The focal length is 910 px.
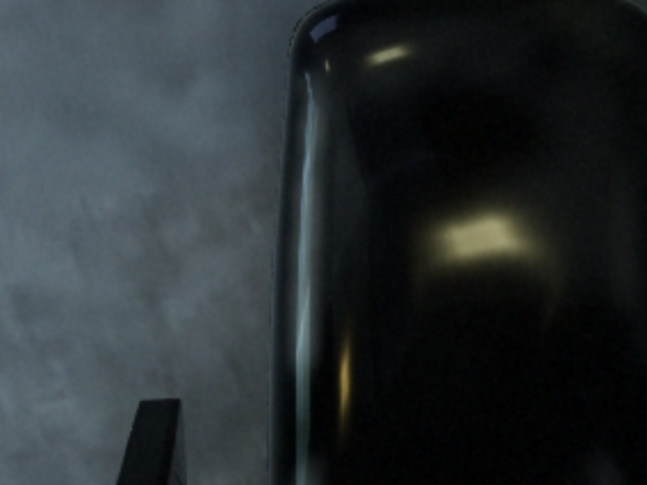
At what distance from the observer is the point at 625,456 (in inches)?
5.76

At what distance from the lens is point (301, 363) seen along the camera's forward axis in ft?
0.465

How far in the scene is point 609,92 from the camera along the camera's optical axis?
133 mm

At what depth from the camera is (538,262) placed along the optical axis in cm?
13.6

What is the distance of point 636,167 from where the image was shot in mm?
136

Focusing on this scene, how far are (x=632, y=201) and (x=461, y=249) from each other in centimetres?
2.6

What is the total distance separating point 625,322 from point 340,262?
0.143 ft

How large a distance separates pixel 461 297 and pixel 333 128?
1.24 inches

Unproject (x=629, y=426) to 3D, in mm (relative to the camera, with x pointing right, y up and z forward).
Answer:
(47, -28, 145)

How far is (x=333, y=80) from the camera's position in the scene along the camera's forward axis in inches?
5.19

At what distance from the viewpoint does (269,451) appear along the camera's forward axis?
15.5 centimetres

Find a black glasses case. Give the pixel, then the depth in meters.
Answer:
(488,283), 0.137 meters

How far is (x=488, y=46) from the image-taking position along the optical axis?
132mm

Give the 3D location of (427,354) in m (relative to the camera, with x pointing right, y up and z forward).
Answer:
(0.016, -0.017, 0.139)

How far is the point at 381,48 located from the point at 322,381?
5.1 centimetres
